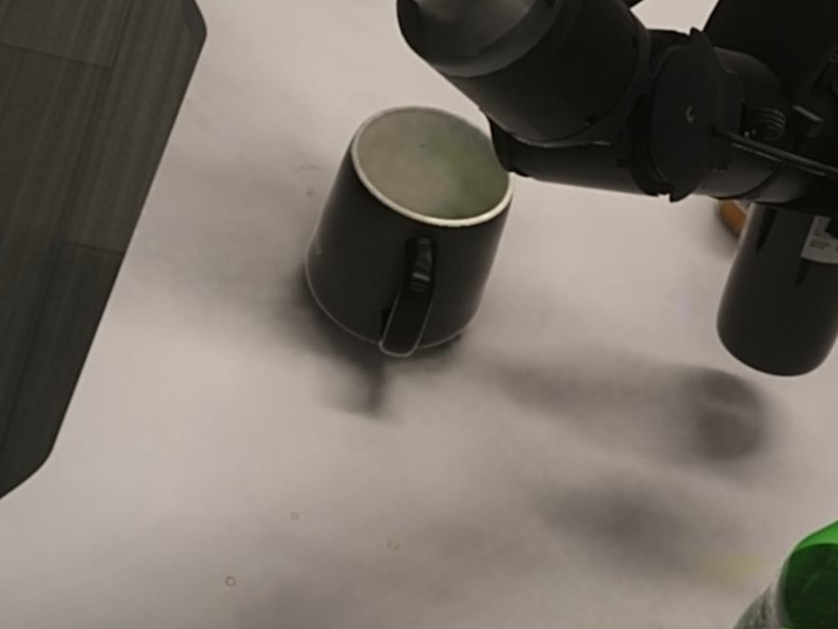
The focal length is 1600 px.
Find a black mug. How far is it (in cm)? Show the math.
Pixel: (416, 168)
Edge pixels: (368, 340), (456, 113)
Size in pixels = √((456 - 368)² + (340 - 113)²) = 243 px
Physical size ≈ 12.1 cm
Depth = focal length · physical size / size in pixels = 1600 · 12.1 / 243 = 79.7 cm
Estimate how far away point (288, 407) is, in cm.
76.4
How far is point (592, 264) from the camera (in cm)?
88.8
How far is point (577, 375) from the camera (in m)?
0.829
